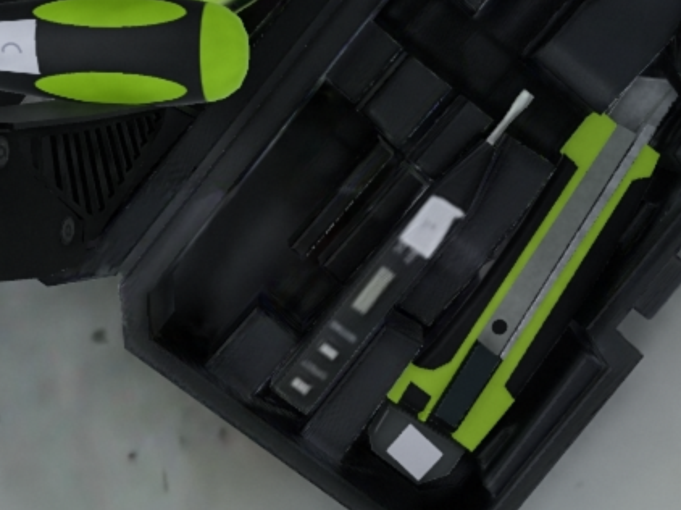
Query: The black voltage tester less wide than 3 centimetres?
Result: Yes
Query: What distance is the black voltage tester from the camera at (cm)? Just the number.
Result: 27.7
Query: What would the black voltage tester measure tip to tip (cm)? Just the number.
Result: 13.0
